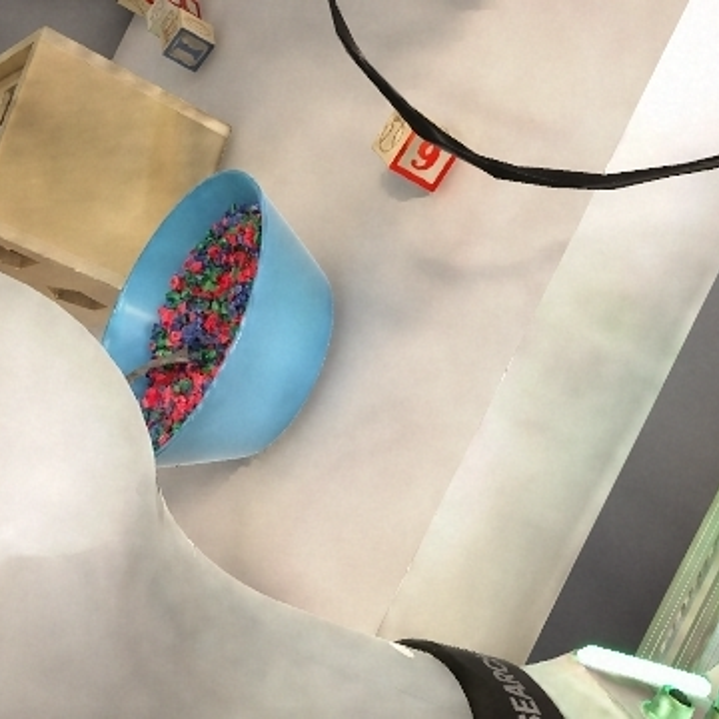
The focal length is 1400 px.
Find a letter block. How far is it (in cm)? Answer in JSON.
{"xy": [190, 44], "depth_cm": 105.5}
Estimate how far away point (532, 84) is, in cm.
69.4
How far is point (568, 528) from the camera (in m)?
0.664
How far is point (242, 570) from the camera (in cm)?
73.4
